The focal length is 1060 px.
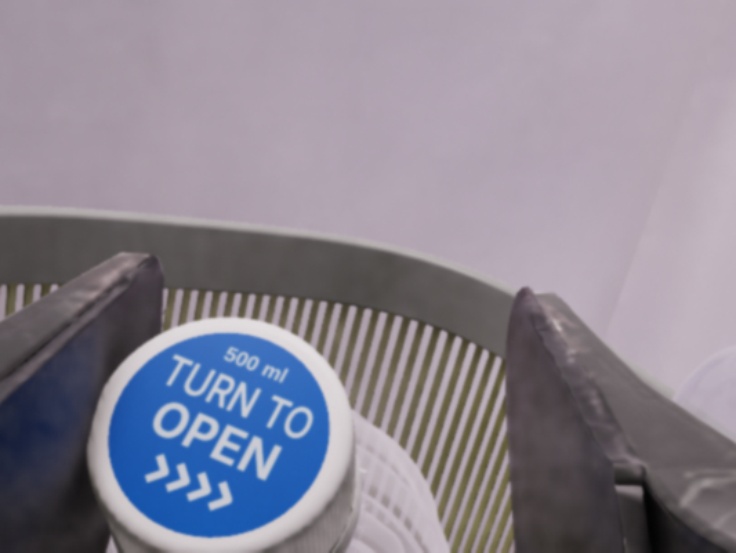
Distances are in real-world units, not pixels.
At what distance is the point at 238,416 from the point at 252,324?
0.040ft

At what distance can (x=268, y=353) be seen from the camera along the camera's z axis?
125 mm

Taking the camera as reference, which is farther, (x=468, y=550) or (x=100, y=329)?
(x=468, y=550)

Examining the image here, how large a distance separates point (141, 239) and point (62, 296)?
249 mm

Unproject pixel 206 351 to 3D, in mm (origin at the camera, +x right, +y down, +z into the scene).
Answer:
(-19, 9, 125)

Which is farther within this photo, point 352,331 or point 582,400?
point 352,331

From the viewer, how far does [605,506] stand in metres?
0.089

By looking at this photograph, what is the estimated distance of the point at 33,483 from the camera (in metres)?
0.102

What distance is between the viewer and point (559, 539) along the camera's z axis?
108mm

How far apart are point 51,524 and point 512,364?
0.206ft

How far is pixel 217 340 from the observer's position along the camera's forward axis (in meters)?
0.125

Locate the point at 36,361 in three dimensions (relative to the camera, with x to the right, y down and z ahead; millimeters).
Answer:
(-32, 8, 101)

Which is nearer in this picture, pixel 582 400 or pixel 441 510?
pixel 582 400

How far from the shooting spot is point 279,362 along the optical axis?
0.124m

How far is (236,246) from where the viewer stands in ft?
1.257

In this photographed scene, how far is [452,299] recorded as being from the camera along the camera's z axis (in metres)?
0.402

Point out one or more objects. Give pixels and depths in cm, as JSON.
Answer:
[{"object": "green bin", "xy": [379, 279], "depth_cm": 40.5}]

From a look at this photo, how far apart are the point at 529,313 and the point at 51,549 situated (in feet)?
0.202
